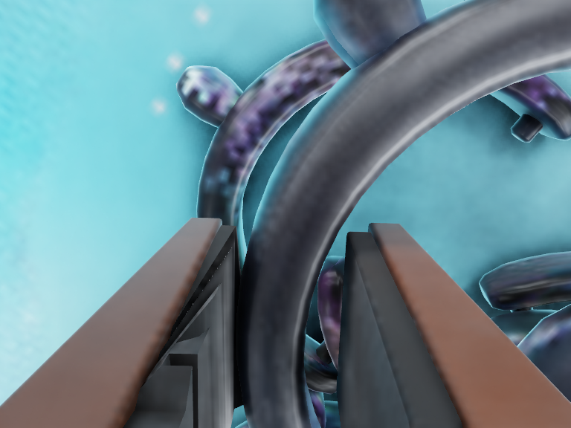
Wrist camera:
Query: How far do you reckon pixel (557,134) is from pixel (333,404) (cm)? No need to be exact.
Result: 9 centimeters.
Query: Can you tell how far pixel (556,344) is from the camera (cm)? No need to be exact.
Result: 8 centimeters.
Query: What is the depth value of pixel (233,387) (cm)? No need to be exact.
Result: 6 centimeters.
